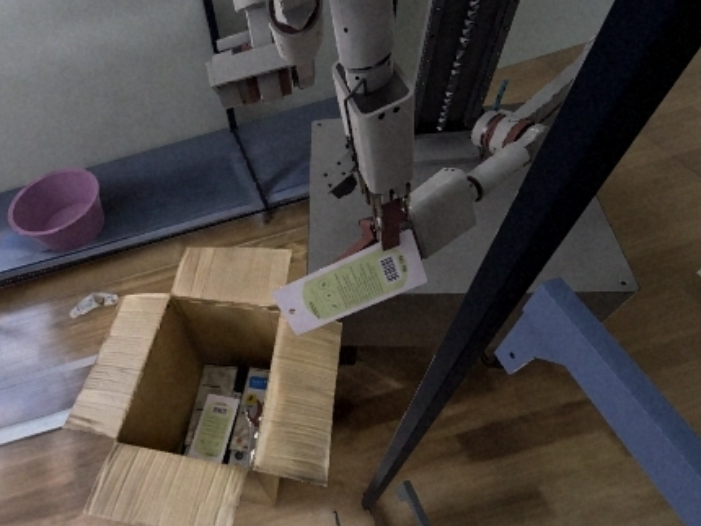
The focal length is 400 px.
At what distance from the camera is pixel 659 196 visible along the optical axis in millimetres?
1609

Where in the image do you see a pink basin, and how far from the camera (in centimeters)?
(54, 204), 129.2 centimeters

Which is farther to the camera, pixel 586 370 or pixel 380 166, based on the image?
pixel 380 166

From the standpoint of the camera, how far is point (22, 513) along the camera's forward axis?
74.2 cm

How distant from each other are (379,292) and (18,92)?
4.799ft

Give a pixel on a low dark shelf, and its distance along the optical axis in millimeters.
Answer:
[216,166], 1503 millimeters

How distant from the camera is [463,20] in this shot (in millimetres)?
905

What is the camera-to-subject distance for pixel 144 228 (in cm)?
128.2

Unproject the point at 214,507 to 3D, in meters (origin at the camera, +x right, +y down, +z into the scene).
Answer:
(-0.194, 0.353, 0.489)

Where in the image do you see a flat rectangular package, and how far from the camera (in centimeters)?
(352,284), 54.3 centimeters

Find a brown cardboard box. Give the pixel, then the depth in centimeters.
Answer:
(129, 404), 59.9 centimeters

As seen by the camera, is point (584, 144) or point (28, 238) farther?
point (28, 238)

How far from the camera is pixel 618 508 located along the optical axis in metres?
0.947

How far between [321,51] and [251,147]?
0.421 meters

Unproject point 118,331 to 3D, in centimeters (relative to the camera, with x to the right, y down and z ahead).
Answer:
(-46.6, 13.6, 70.0)

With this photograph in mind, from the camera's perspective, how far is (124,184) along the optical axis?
1.425 meters

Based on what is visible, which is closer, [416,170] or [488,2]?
[488,2]

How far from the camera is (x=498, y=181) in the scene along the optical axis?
63.0 centimetres

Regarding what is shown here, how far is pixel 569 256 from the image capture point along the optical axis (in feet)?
2.854

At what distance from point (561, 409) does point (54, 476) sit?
131.1 centimetres

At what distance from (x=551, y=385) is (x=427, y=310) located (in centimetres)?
51.2
